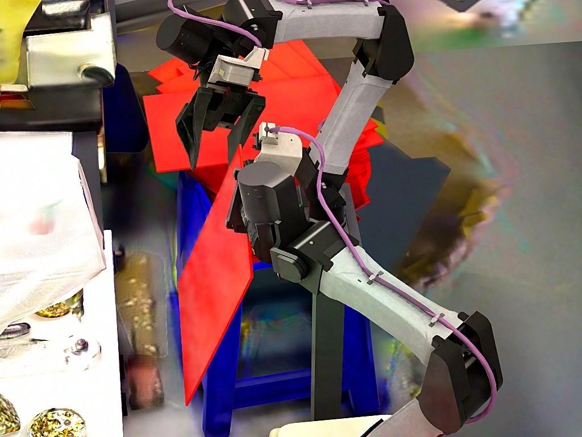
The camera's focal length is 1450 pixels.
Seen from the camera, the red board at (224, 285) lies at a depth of 2.1 meters.
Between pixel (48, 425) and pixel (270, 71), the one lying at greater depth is pixel (270, 71).
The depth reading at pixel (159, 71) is 2.9 meters.
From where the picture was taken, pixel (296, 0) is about 2.2 meters away.
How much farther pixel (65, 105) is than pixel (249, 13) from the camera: 0.6 meters.
